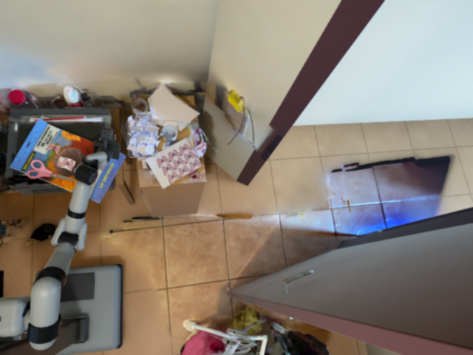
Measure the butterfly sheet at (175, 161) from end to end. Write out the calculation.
Physical size ≈ 21.0 cm
Endpoints: (154, 174), (194, 150)
Size in pixels = √((194 - 154)² + (174 - 150)²) = 47 px
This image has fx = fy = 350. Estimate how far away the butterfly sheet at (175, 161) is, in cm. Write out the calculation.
Distance from the camera = focal length × physical size / size in pixels = 350 × 21.0 / 47 = 156.4 cm
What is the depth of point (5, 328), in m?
1.07
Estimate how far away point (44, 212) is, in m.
2.30
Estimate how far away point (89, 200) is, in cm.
236.9
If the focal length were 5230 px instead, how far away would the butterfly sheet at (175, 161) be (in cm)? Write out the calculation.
Distance from the camera = focal length × physical size / size in pixels = 5230 × 21.0 / 47 = 2336.8 cm
